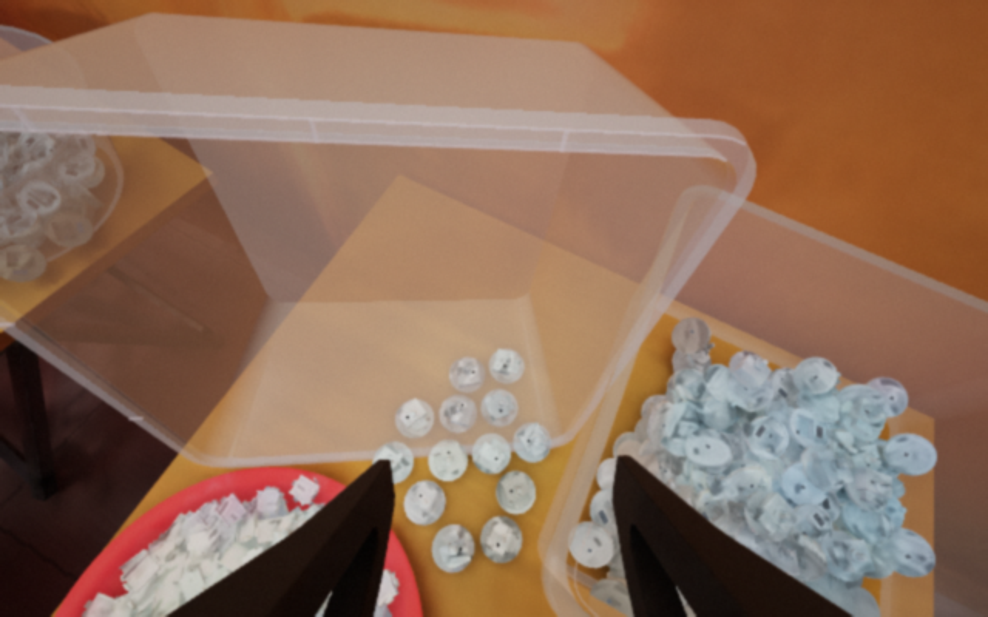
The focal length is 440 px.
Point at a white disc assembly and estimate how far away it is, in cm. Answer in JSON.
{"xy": [417, 498], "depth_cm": 33.8}
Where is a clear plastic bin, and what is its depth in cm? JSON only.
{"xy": [329, 267], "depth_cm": 37.1}
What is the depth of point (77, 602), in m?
0.285
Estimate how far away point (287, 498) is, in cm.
33.1
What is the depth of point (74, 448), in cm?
81.2
